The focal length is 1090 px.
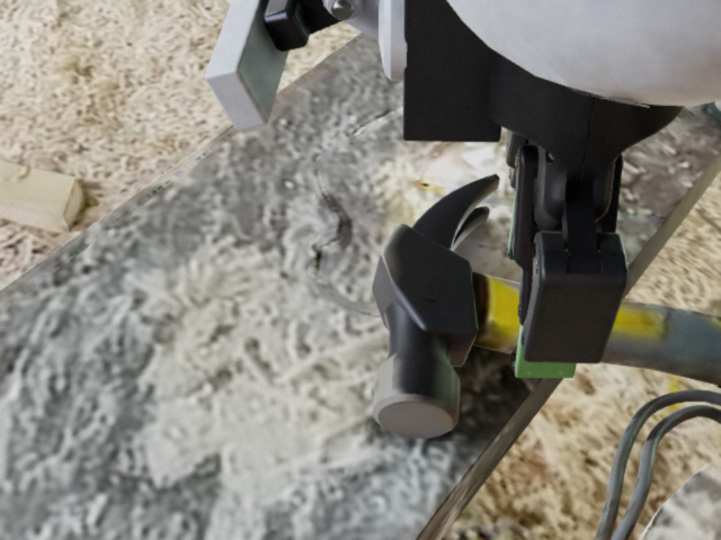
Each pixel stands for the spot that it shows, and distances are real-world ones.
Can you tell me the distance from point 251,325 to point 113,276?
65 millimetres

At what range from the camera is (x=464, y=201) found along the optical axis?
482 mm

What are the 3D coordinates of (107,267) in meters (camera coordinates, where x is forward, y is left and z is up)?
(0.473, 0.110, 0.001)

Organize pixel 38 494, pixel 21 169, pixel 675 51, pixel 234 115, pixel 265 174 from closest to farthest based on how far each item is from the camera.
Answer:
pixel 675 51, pixel 234 115, pixel 38 494, pixel 265 174, pixel 21 169

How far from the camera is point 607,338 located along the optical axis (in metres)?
0.363

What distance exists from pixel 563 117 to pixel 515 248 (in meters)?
0.067

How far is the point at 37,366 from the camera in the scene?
0.436 m

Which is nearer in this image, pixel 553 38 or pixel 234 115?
pixel 553 38

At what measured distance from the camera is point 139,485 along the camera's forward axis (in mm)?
407

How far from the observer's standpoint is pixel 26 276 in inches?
18.31

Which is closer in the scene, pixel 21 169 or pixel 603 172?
pixel 603 172

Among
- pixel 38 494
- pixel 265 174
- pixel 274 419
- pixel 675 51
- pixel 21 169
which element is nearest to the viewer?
pixel 675 51

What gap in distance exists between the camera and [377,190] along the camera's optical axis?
0.524 metres

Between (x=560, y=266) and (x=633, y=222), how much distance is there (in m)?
0.208

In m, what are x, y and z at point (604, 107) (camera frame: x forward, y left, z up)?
(0.326, -0.073, 0.049)

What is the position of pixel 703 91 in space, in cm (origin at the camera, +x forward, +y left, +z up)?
(16.1, -5.0, 2.6)

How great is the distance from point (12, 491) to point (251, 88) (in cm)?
17.8

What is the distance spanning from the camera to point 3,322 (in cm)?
44.8

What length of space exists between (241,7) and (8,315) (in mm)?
180

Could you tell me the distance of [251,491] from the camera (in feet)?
1.349

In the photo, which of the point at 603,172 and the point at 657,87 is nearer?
the point at 657,87

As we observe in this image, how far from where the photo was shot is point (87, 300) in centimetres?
46.0

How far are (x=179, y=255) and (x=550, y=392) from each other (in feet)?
0.586
